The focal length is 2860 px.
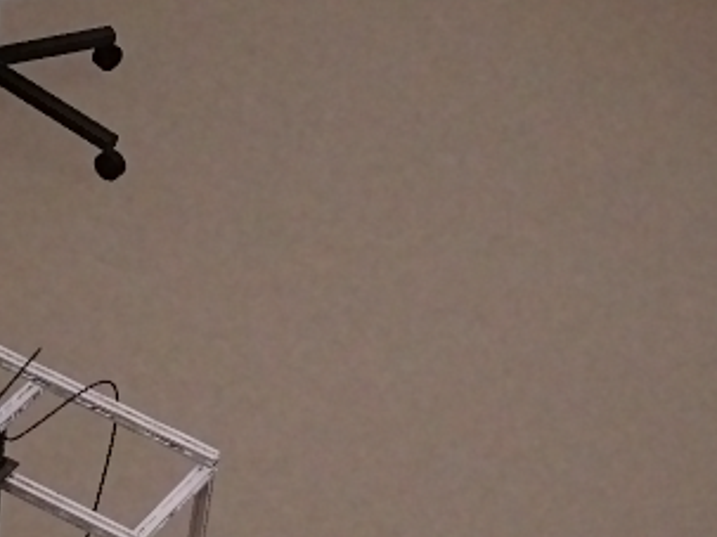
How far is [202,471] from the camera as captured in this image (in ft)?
12.847

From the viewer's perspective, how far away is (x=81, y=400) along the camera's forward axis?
13.051 ft

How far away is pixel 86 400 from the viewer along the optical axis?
396.6 cm

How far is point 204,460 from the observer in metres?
3.917

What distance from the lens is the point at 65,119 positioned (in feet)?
17.348

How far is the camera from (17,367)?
4001 mm

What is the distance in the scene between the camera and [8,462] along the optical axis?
3.816 m
